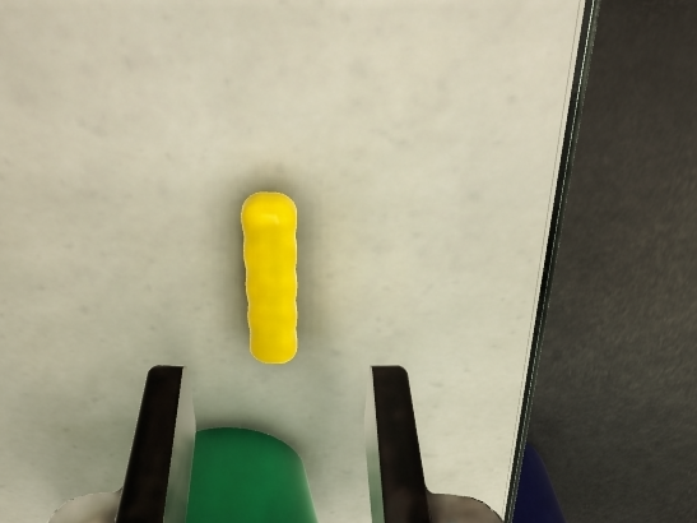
Q1. I want to know the distance between the gripper fingertips and pixel column 461, row 371.
A1. about 8.5 cm

Q2. Euclidean distance, fingertips → pixel column 273, row 351?
A2. about 4.3 cm

